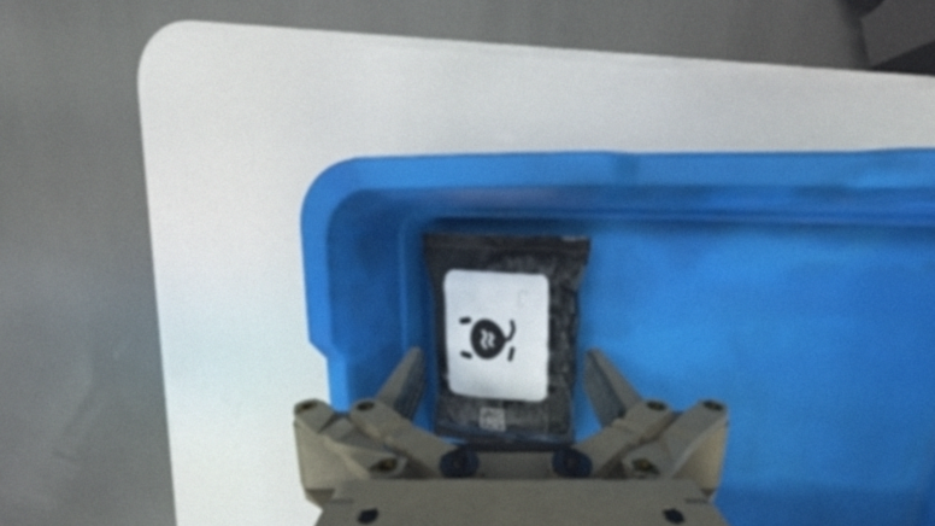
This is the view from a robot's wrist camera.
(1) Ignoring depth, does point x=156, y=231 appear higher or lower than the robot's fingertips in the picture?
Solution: Point x=156, y=231 is higher in the picture.
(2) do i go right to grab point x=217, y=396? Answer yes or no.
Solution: no
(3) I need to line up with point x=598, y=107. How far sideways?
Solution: It's 4.6 cm to the right.
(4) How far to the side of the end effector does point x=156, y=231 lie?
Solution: Approximately 22.6 cm to the left.
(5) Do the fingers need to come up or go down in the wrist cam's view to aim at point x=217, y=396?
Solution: Nudge it down.
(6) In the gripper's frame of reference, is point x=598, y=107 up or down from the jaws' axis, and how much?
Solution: Move 12.2 cm up.
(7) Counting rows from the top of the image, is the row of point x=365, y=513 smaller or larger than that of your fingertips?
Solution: The row number is larger for point x=365, y=513.
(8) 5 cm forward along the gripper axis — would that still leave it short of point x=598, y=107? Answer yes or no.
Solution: no
